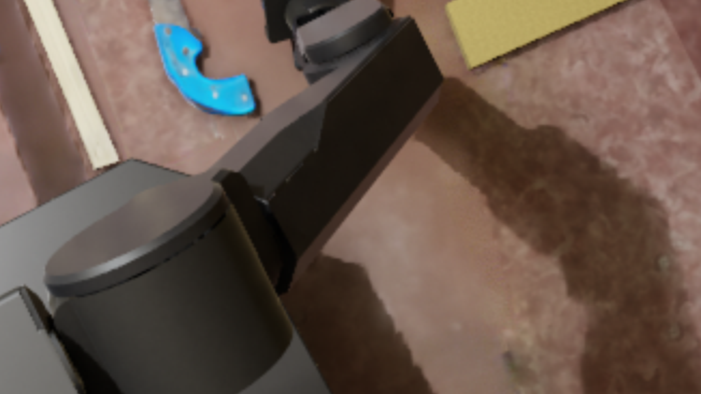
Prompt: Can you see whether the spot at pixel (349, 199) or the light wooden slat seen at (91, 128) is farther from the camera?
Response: The light wooden slat seen at (91, 128) sits farther back.

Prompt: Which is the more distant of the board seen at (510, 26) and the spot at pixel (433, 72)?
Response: I think the board seen at (510, 26).

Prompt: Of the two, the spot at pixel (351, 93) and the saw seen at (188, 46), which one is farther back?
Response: the saw seen at (188, 46)

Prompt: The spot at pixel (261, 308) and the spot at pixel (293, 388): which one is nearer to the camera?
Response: The spot at pixel (261, 308) is closest.

